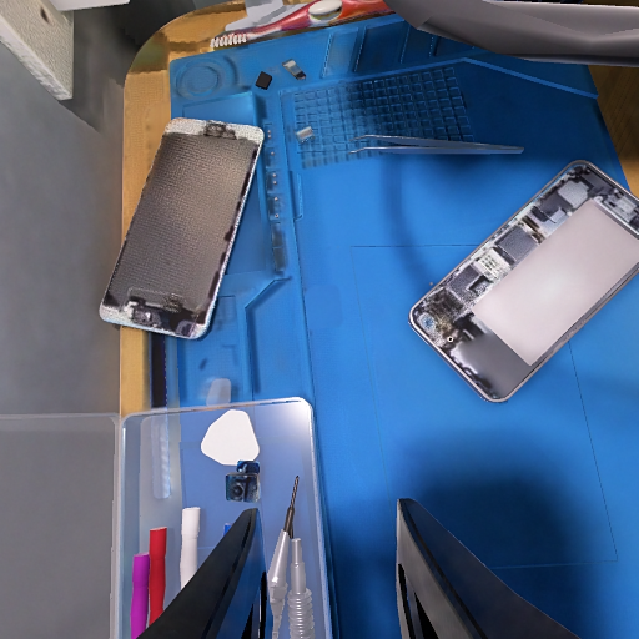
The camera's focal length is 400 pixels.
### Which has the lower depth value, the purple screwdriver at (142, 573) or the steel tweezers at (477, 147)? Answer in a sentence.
Between the steel tweezers at (477, 147) and the purple screwdriver at (142, 573), the nearer to the camera turns out to be the purple screwdriver.

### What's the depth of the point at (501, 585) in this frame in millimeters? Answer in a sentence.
The point at (501, 585) sits 55 millimetres from the camera.

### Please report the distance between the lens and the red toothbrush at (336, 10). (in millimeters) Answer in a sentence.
The red toothbrush at (336, 10) has a depth from the camera of 281 millimetres.

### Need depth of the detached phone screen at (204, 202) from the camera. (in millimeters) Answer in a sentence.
The distance from the camera to the detached phone screen at (204, 202) is 260 millimetres.

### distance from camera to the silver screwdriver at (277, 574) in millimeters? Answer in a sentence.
The silver screwdriver at (277, 574) is at a depth of 194 millimetres.

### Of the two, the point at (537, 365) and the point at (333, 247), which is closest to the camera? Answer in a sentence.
Weighing the point at (537, 365) against the point at (333, 247) for camera distance, the nearer is the point at (537, 365).

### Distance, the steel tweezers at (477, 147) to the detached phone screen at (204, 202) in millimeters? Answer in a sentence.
The Euclidean distance from the steel tweezers at (477, 147) to the detached phone screen at (204, 202) measures 180 millimetres.

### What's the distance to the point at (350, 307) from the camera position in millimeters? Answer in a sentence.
The camera is separated from the point at (350, 307) by 242 millimetres.

